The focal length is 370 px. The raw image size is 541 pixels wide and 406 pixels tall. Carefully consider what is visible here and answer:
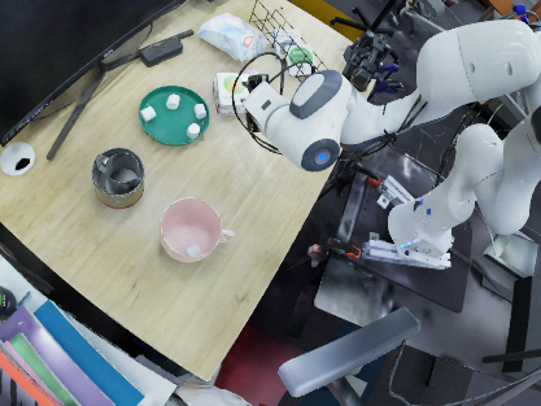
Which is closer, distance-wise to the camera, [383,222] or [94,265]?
[94,265]

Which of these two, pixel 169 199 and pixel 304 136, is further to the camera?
pixel 169 199

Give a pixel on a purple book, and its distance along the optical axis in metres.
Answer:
[74,375], 0.574 metres

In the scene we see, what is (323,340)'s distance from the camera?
5.245ft

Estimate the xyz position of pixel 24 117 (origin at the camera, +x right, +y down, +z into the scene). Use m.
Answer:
(-0.548, -0.183, 0.669)

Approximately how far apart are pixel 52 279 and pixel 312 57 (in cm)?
130.8

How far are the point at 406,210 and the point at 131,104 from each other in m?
0.777

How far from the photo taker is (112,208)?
757 millimetres

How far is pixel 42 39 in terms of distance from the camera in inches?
23.70

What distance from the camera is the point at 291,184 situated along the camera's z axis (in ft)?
3.097

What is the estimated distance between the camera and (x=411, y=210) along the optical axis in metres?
0.913

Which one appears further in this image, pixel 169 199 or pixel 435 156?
pixel 435 156

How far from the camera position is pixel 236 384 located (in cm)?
140.2

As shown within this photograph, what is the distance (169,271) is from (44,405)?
0.385 meters

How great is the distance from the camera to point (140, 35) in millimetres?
969

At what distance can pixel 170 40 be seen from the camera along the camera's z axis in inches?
37.67

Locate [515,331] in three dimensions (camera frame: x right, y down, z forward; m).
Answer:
(0.865, 0.463, 1.041)

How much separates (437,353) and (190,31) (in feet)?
4.029
